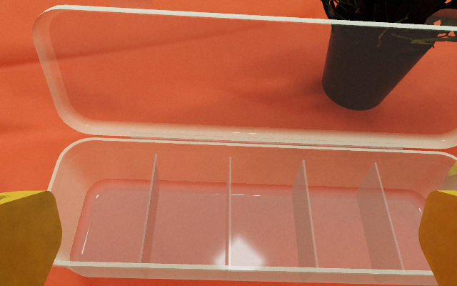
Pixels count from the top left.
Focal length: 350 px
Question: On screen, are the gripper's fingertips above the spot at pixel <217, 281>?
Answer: Yes

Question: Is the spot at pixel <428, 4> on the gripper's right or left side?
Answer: Right

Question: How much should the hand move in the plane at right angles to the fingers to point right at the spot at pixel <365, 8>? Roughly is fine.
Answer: 4 inches to the right, then 1 inch up

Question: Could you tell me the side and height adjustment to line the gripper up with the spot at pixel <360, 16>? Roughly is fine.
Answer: 4 inches to the right, then 1 inch up

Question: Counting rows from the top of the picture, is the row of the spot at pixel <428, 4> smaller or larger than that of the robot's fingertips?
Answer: Smaller

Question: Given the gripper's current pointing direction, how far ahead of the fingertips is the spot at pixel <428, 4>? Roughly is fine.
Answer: About 6 inches

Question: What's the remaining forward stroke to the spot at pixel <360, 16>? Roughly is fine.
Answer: About 8 inches

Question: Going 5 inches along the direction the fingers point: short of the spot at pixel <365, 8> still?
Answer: Yes

